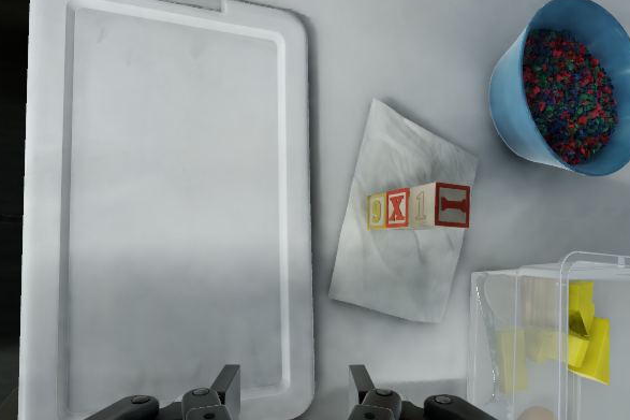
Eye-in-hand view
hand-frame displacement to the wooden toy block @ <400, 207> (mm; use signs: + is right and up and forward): [+79, +90, +118]
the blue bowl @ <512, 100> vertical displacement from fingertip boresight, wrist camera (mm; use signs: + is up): +194
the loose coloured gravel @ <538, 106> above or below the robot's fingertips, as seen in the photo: above
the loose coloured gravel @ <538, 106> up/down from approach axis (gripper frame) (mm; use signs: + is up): +194
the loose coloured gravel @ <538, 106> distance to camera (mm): 389
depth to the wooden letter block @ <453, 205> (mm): 276
